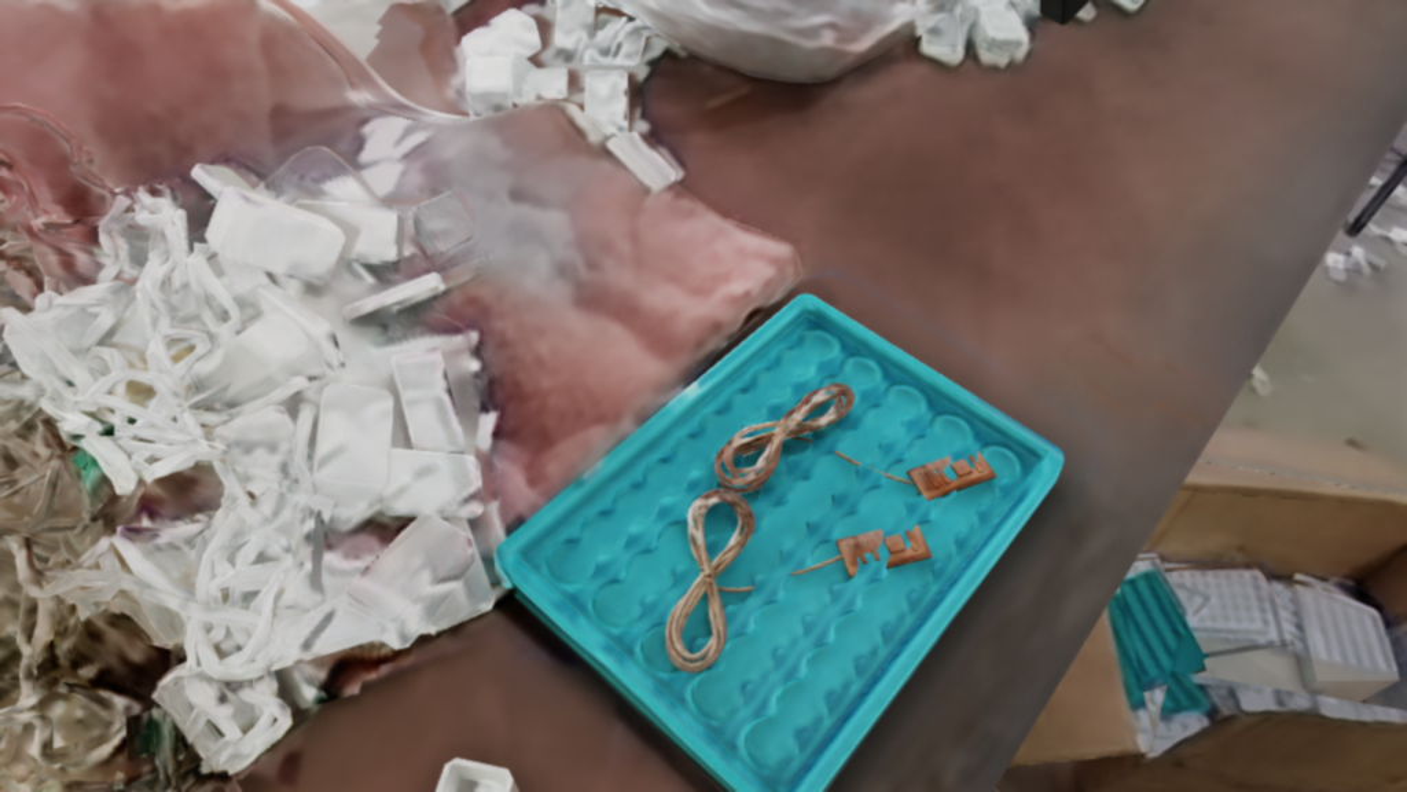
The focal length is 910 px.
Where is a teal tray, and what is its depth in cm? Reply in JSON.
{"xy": [866, 635], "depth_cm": 22.2}
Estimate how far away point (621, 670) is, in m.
0.20
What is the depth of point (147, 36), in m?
0.23
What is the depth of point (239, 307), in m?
0.22
